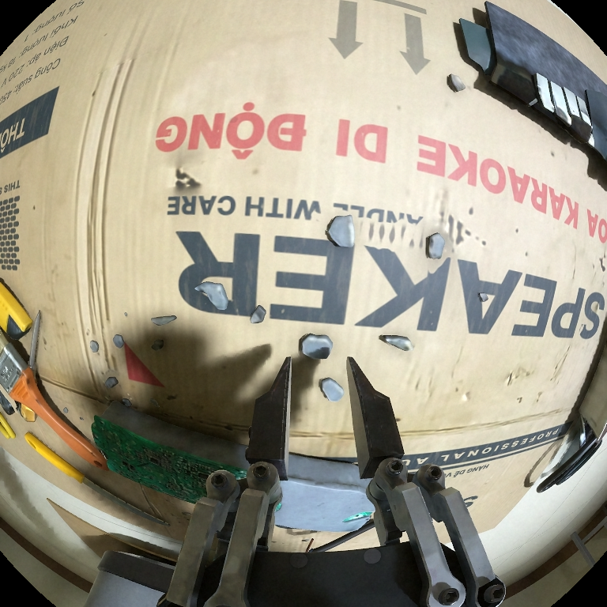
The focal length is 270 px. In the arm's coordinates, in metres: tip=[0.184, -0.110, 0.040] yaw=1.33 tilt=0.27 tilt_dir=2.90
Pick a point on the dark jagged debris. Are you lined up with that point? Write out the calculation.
Dark jagged debris: pixel (513, 83)
Spot straight below the gripper: (317, 344)
Gap right in the picture ≈ 0.130 m
Gap up in the picture ≈ 0.178 m
Picture right, in the arm's axes = (cos(yaw), sin(yaw)) = (cos(1.33), sin(1.33)) = (0.238, 0.971)
Picture up, in the arm's axes = (-sin(yaw), cos(yaw)) = (-0.971, 0.238)
Move = gap right × picture right + gap up × picture up = 0.130 × (0.238, 0.971) + 0.178 × (-0.971, 0.238) = (-0.142, 0.169) m
Goal = tip + move = (0.184, -0.110) + (-0.142, 0.169) = (0.042, 0.059) m
Distance to move = √((-0.142)² + 0.169²) = 0.221 m
Lined up (within 0.02 m)? 0.221 ≥ 0.02, so no
